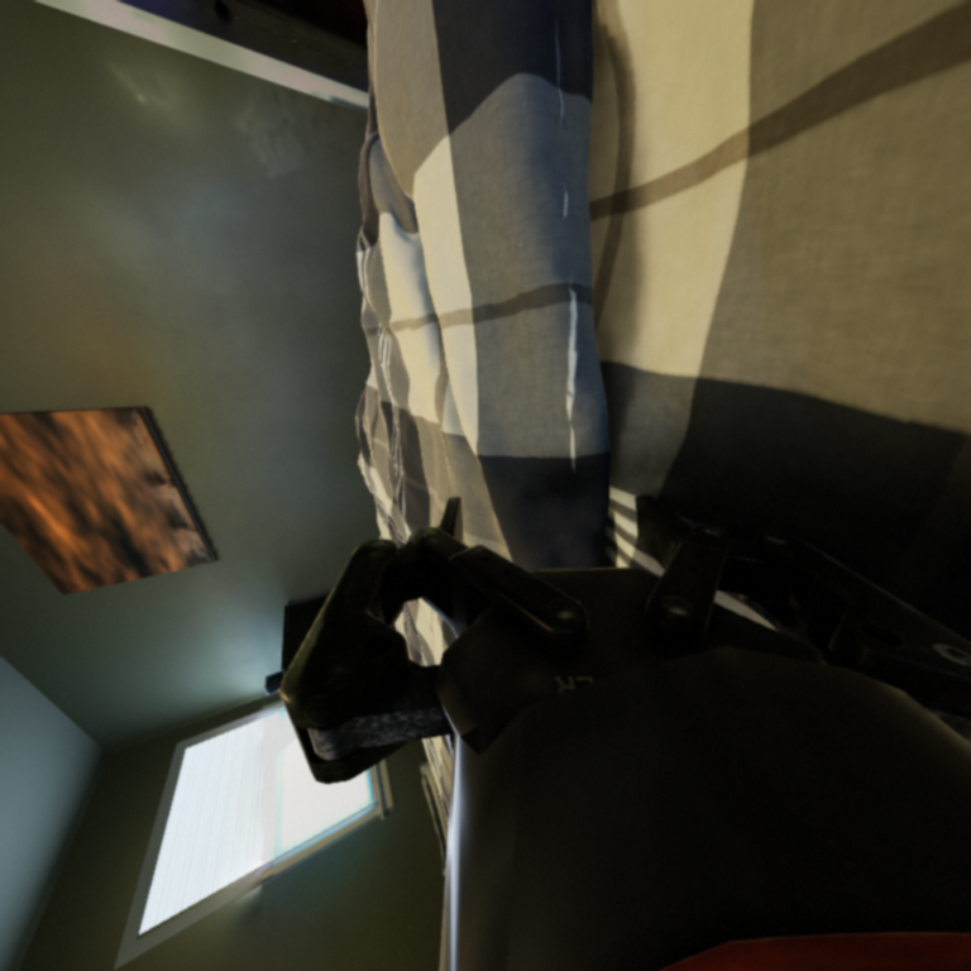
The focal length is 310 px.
**Question:** If I wanted my jaws lined up with the point at (391, 502), how far would I slide sideways in cm? No need to be exact. Use signs: + is left.
**Answer:** 18

**Question:** Relative to the gripper, where exactly is the point at (527, 33): left/right, above/below, ahead/behind in cm? No need to be exact. Use signs: + is left and up and forward.
**Answer:** [1, 20, 2]

**Question:** Along the hand's up/down axis, how far is the point at (582, 228) from the gripper's pointing line in cm? No need to be exact. Positive means up.
**Answer:** 13

